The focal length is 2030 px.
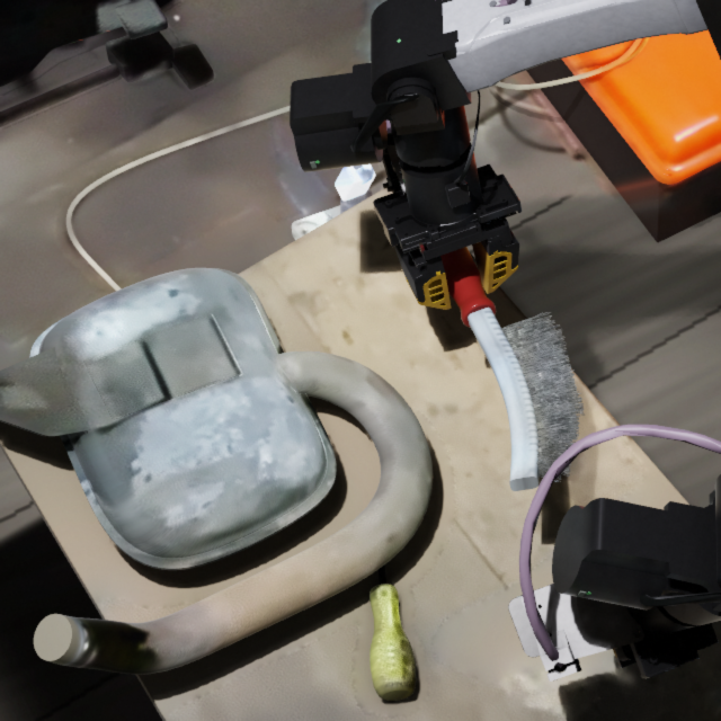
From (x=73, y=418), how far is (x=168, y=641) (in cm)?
20.3

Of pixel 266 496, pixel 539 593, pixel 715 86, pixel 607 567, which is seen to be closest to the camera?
pixel 607 567

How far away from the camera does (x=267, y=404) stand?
158.4 centimetres

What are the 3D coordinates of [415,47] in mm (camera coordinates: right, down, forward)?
(38, -219, 1418)

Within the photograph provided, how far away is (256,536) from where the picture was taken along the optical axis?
1.573 m

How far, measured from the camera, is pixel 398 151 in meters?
1.524

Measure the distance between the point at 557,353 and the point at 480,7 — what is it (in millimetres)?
295

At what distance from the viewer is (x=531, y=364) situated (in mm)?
1555

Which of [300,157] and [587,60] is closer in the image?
[300,157]

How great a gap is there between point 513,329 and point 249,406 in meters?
0.215

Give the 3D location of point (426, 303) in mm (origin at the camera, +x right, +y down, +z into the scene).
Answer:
(52, -45, 1605)

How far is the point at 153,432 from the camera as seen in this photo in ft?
5.160

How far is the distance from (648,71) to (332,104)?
553 millimetres

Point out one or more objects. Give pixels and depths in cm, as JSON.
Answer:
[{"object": "wire brush", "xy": [552, 424], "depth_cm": 152.4}, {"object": "grey exhaust muffler", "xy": [166, 350], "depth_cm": 160.9}, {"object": "yellow green screwdriver", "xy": [394, 681], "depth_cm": 153.1}, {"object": "white power cable", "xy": [68, 219], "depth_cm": 206.9}]

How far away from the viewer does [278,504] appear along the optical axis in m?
1.570

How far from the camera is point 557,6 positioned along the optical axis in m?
1.387

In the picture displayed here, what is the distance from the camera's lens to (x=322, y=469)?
5.226ft

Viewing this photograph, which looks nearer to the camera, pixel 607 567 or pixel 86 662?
pixel 607 567
